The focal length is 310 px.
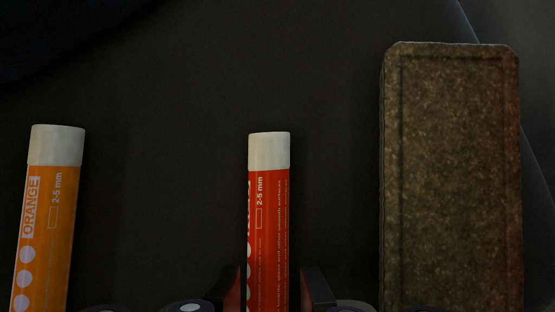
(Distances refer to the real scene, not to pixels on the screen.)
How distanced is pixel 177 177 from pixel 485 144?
0.418 feet

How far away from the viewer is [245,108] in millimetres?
145

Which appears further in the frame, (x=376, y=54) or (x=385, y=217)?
(x=376, y=54)

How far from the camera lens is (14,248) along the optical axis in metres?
0.131

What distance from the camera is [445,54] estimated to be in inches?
4.54

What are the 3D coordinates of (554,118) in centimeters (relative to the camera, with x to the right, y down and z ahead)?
(26.0, -3.5, 28.7)

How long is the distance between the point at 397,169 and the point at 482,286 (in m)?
0.053

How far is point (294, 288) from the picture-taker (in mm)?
138

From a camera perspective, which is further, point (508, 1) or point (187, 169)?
point (508, 1)

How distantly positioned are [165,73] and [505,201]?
0.153 m

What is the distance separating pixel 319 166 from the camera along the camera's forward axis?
0.143m

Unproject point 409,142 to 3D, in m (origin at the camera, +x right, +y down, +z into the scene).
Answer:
(0.049, -0.005, 0.114)

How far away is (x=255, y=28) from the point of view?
0.487 ft

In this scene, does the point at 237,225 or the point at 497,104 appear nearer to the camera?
the point at 497,104

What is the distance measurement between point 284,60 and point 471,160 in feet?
0.295

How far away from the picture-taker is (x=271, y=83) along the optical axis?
0.479 feet

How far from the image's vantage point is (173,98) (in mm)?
144
